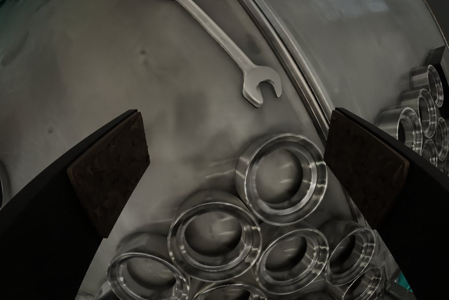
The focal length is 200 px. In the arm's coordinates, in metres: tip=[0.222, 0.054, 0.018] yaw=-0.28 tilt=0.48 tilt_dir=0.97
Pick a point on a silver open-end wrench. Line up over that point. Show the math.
Silver open-end wrench: at (250, 87)
Spot straight below the gripper: (216, 140)
Gap right in the image ~ 0.031 m
Gap up in the image ~ 0.048 m
Image right, in the arm's axes = (cos(yaw), sin(yaw)) = (cos(-0.28), sin(-0.28)) = (0.961, -0.276)
Image up, in the arm's axes = (-sin(yaw), cos(yaw)) = (0.276, 0.961)
Move = gap right * image right + gap up * image up = 0.031 * (0.961, -0.276) + 0.048 * (0.276, 0.961) = (0.043, 0.038) m
Goal = tip + move = (0.222, 0.054) + (0.043, 0.038) = (0.265, 0.092) m
Distance to move = sqrt(0.043**2 + 0.038**2) = 0.057 m
Lined up to begin with (within 0.02 m)? 0.057 >= 0.02, so no
